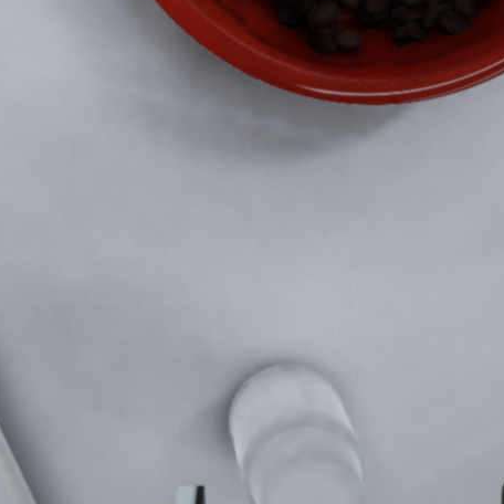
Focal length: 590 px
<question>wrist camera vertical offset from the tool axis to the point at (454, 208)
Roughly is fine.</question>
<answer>To line the gripper up with the point at (454, 208) in its own frame, it must move 3 inches up.</answer>
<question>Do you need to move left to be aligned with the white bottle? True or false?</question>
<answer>True.</answer>
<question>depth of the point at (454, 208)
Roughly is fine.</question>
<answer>The point at (454, 208) has a depth from the camera of 9 inches.</answer>
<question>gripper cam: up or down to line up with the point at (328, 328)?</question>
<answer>For pointing at the point at (328, 328), the required shift in the wrist image is up.</answer>
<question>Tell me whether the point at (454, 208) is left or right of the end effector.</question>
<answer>In the photo, the point at (454, 208) is found to the right of the gripper.</answer>
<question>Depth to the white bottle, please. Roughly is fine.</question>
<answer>In this image, the depth of the white bottle is roughly 7 inches.</answer>
